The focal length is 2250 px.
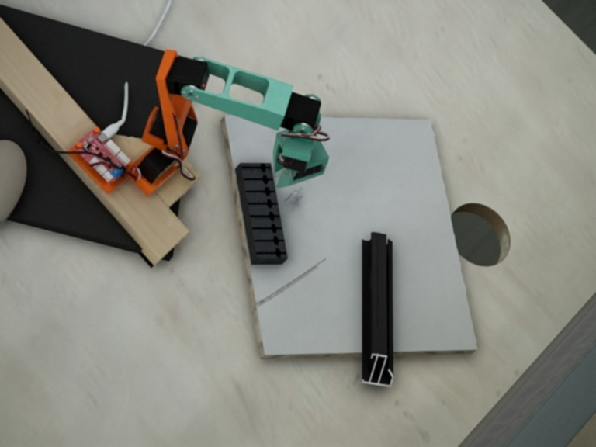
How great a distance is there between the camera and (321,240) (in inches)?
99.68

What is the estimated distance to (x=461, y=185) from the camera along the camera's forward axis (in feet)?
8.72

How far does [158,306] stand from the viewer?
2437mm

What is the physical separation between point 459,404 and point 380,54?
44.2 cm

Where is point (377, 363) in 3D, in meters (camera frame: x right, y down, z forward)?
(0.088, 0.155, 2.493)

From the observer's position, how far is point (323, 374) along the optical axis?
2481 mm

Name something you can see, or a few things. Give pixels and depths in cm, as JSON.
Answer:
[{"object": "black slotted holder", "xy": [258, 198], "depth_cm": 250.1}, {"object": "black profile", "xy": [380, 350], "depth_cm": 247.3}]

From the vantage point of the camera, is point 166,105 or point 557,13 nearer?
point 166,105

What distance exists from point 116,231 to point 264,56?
1.038ft

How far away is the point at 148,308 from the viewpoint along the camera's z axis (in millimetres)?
2431

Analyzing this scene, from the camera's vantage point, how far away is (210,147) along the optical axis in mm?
2544

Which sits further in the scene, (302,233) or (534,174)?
(534,174)

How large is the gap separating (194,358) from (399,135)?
395mm

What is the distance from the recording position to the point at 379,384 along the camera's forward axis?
97.80 inches

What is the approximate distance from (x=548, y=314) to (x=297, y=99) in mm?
479

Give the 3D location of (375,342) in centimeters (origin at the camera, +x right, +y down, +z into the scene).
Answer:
(8.6, 13.1, 247.5)

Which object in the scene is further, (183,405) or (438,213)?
(438,213)

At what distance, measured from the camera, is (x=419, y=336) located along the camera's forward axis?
2531 mm
